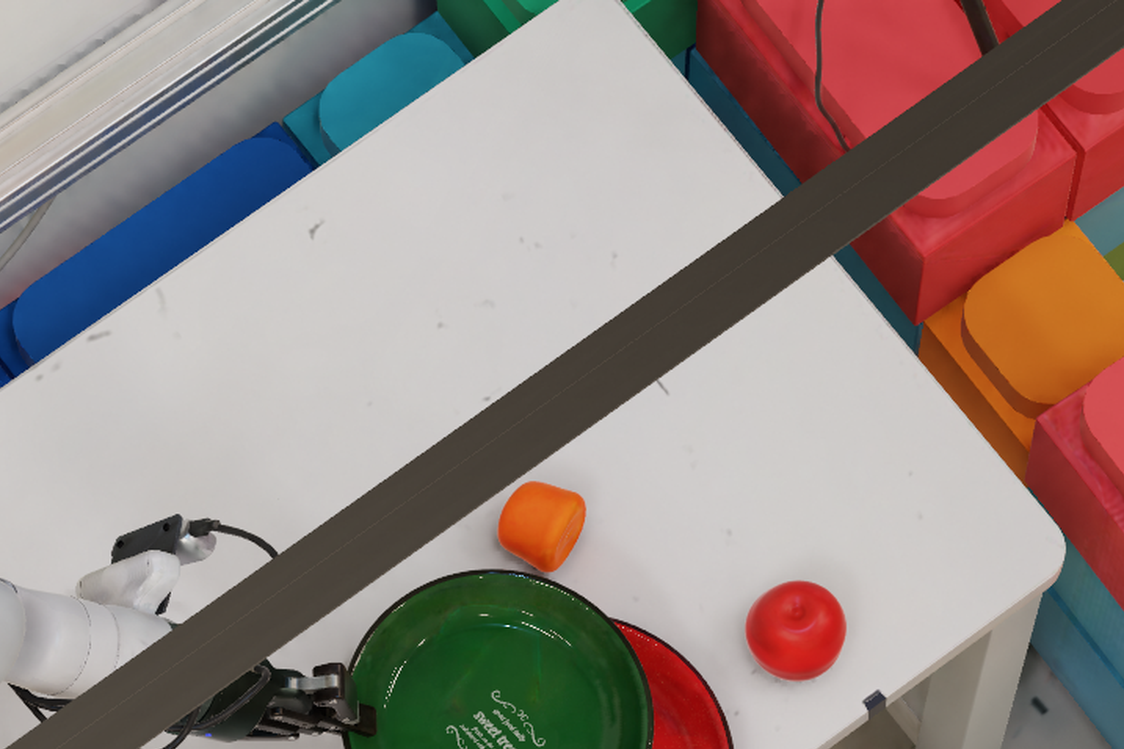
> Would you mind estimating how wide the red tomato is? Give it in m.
0.07m or so.
